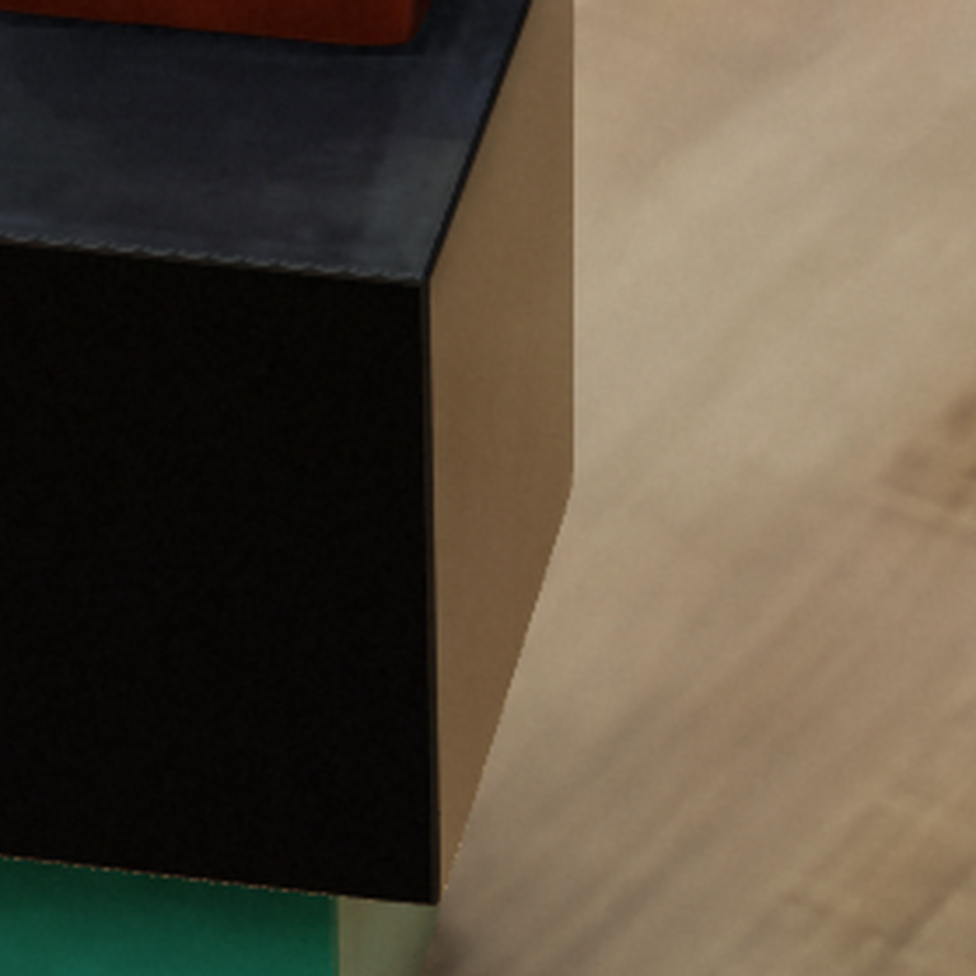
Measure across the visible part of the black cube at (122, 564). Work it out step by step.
Physical size ~ 7.6 cm
Edges: (122, 25), (122, 871)
Apparent size = 871 - 25 = 846 px
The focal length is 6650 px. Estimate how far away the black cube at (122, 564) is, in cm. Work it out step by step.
Distance from the camera = focal length * physical size / apparent size = 6650 * 7.6 / 846 = 59.7 cm
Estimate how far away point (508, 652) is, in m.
0.614
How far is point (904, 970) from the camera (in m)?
0.655
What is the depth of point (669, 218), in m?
0.761
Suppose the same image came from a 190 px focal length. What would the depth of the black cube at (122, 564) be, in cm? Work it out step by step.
Distance from the camera = focal length * physical size / apparent size = 190 * 7.6 / 846 = 1.7 cm
